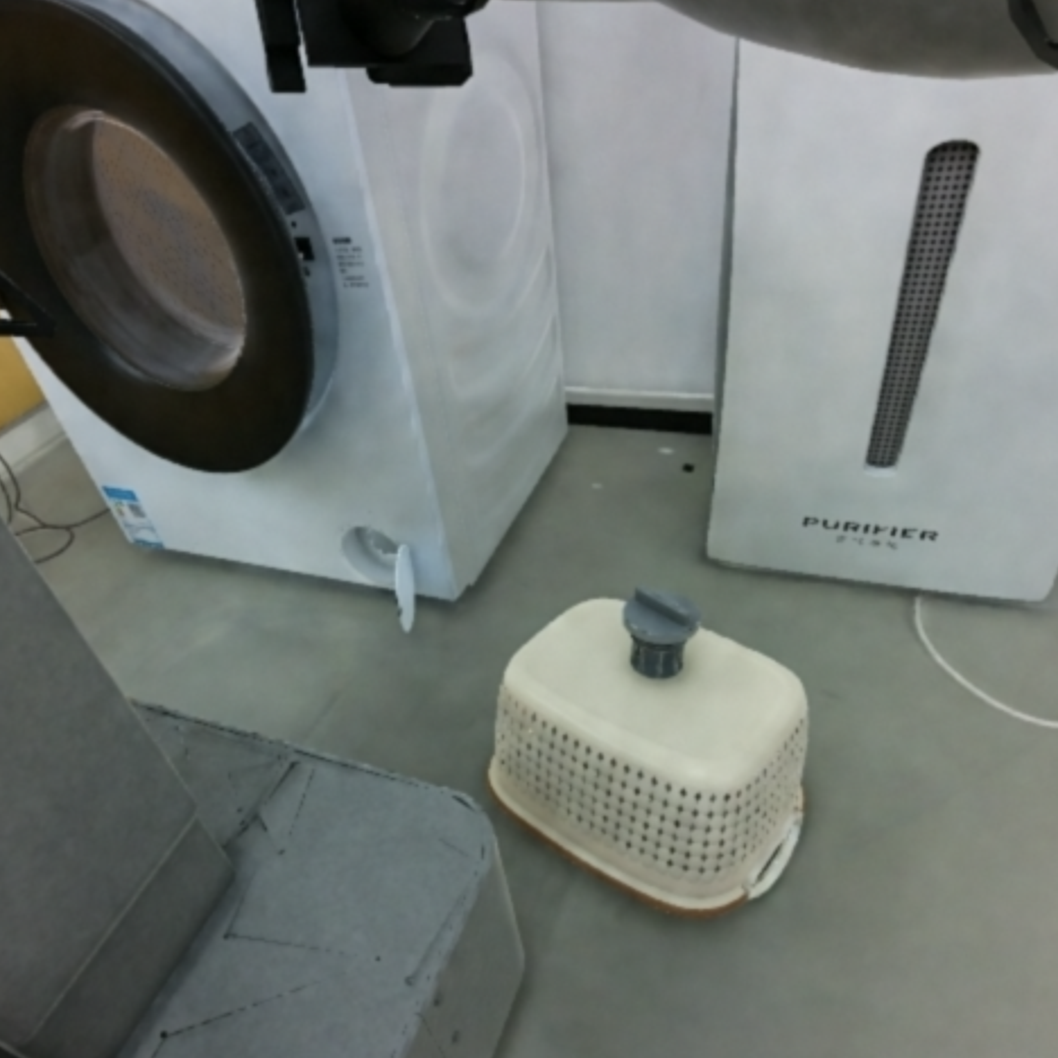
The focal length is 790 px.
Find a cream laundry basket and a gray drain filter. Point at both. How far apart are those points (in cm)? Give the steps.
Cream laundry basket: at (731, 740), depth: about 64.5 cm
Gray drain filter: at (656, 631), depth: about 66.8 cm
Offset across the image: about 10.4 cm
Depth offset = 66.8 - 64.5 = 2.3 cm
Total distance = sqrt(offset across the image^2 + depth offset^2) = sqrt(10.4^2 + 2.3^2) = 10.7 cm
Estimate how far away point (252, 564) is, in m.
1.238
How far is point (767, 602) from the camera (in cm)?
98.9
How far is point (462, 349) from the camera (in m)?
0.933
